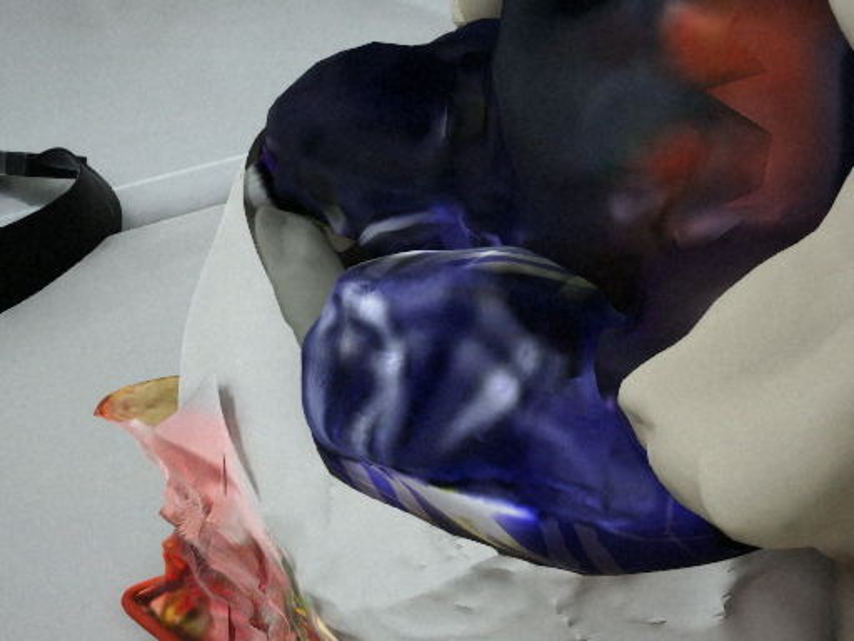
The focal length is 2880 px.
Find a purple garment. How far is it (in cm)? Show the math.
Location: (449, 424)
Edges: (487, 542), (578, 276)
Size in the image = √((578 − 487)² + (542 − 276)²) = 281 px
Actual size ≈ 7.3 cm
Depth = focal length × actual size ÷ size in the image = 2880 × 7.3 ÷ 281 = 74.8 cm
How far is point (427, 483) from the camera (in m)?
0.75
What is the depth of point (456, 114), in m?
0.80
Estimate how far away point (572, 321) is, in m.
0.74
